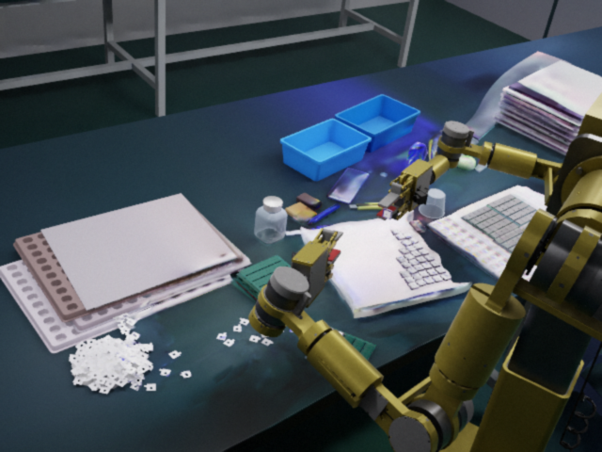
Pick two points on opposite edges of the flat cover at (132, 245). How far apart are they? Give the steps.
Actual span ≈ 36.6 cm
Endpoints: (63, 270), (204, 221)
Span in the image = √((204 - 63)² + (270 - 221)²) = 149 px
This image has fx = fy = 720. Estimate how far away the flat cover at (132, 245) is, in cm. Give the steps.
Distance = focal length · actual span / span in the image = 720 · 36.6 / 149 = 176.9 cm
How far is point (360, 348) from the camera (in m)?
1.567
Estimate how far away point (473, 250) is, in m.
1.908
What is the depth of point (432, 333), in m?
1.638
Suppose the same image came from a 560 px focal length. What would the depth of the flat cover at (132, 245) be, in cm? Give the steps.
Distance = focal length · actual span / span in the image = 560 · 36.6 / 149 = 137.6 cm
